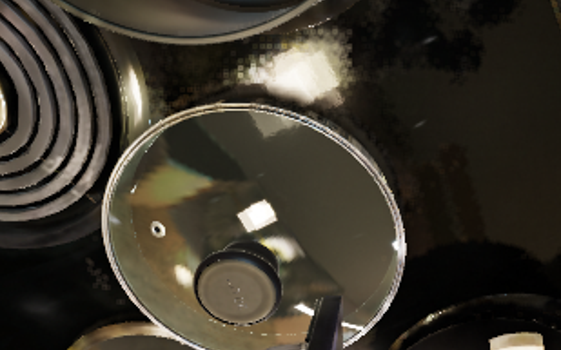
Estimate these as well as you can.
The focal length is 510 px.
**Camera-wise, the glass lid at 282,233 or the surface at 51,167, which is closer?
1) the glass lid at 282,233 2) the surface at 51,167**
1

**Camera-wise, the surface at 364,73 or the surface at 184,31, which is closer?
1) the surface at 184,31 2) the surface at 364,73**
1

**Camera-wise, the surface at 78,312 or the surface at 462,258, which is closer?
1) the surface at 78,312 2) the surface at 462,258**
2

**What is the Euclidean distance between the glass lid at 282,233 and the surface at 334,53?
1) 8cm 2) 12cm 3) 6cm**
2

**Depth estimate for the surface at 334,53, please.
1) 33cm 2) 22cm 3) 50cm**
1

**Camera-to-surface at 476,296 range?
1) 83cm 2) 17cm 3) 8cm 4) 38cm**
4

